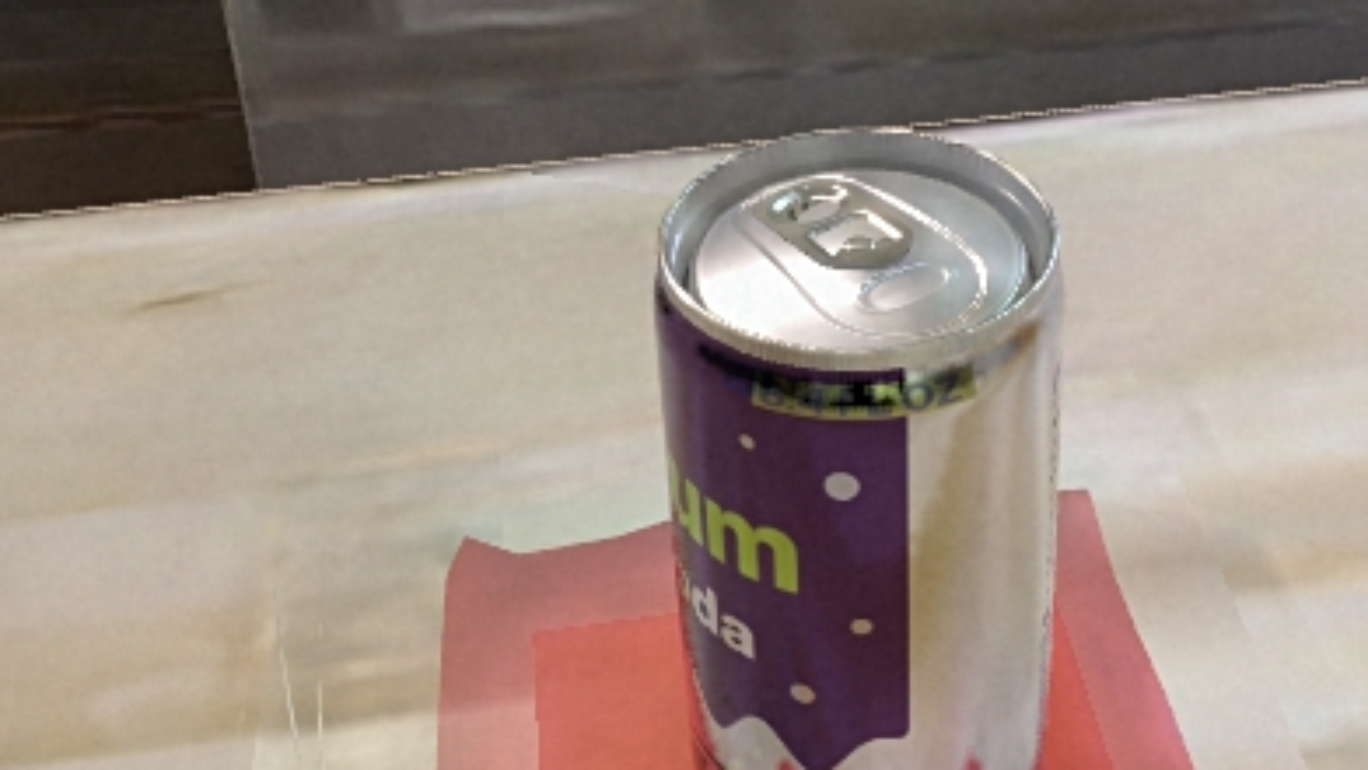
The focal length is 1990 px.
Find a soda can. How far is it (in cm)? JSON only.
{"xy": [834, 523], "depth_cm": 24.1}
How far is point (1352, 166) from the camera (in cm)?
52.1
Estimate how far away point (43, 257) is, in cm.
49.1
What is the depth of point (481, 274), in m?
0.482
